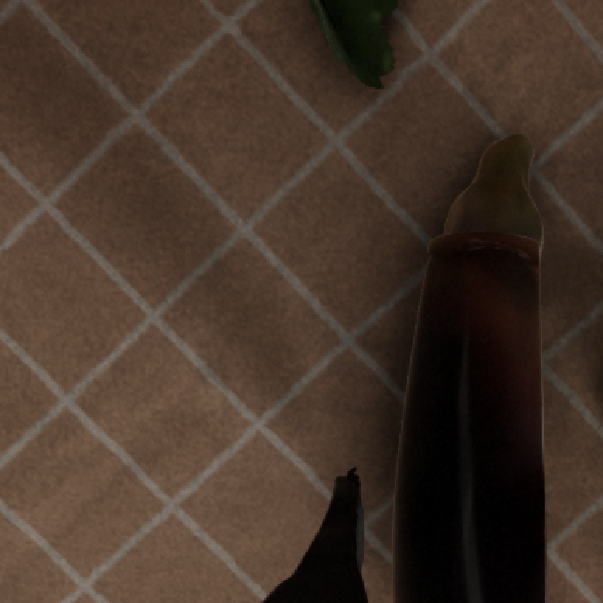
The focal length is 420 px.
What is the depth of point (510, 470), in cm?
9.7
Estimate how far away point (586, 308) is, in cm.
13.5
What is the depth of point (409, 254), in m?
0.131
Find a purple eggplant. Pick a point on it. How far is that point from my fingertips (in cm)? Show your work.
Where the fingertips would meet: at (485, 507), depth ≈ 11.2 cm
Purple eggplant: at (448, 460), depth ≈ 10.1 cm
Forward = object depth − fingertip depth = 10.1 − 11.2 = -1.1 cm
Right of the fingertips ≈ -1.3 cm
Down from the fingertips ≈ -1.6 cm
Straight-line distance = √(forward² + right² + down²) = √((-1.1)² + (-1.3)² + (-1.6)²) = 2.3 cm
